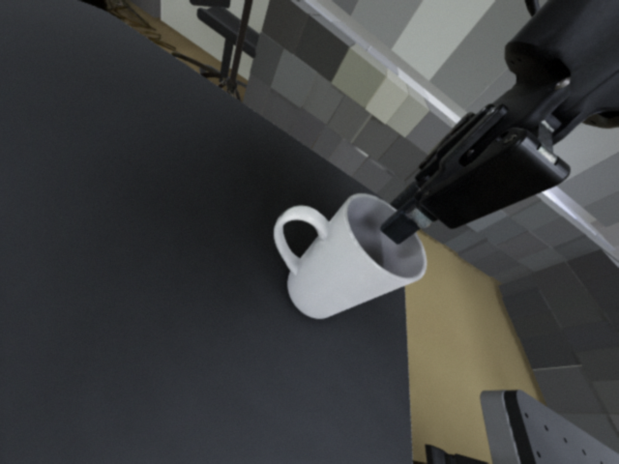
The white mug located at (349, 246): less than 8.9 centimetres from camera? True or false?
false
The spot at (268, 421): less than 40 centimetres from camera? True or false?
true
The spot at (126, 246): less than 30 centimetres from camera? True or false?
true
